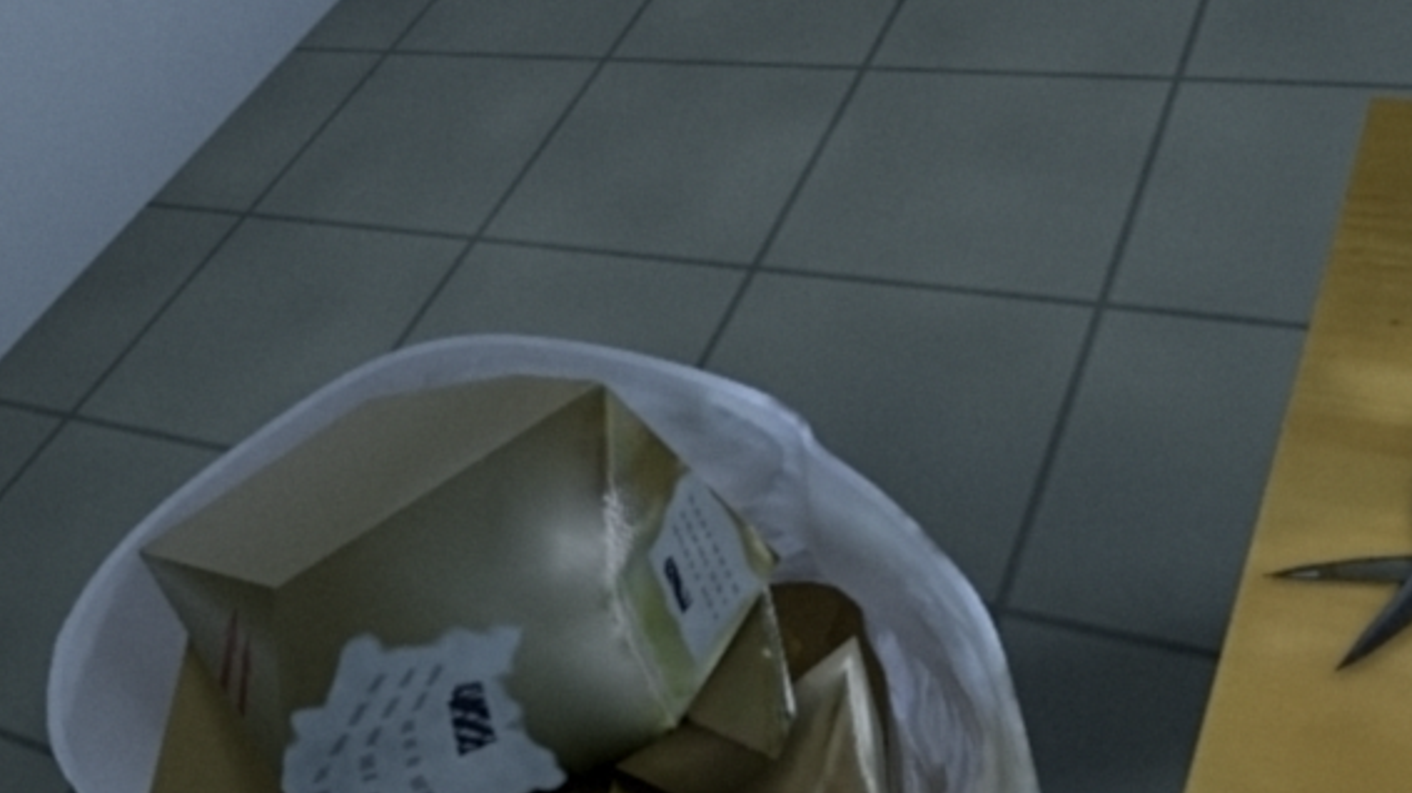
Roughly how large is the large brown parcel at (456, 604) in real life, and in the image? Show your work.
Physical span ≈ 28.7 cm
Edge pixels: (247, 733), (686, 463)
Apparent span = √((686 − 247)² + (733 − 463)²) = 515 px
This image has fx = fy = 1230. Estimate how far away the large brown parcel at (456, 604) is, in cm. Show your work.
Distance from the camera = focal length × physical span ÷ apparent span = 1230 × 28.7 ÷ 515 = 68.5 cm
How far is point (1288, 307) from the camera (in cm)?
184.4
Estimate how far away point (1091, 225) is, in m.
2.044
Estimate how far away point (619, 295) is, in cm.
220.6
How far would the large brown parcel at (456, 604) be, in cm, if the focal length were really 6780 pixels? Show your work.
Distance from the camera = focal length × physical span ÷ apparent span = 6780 × 28.7 ÷ 515 = 377.8 cm
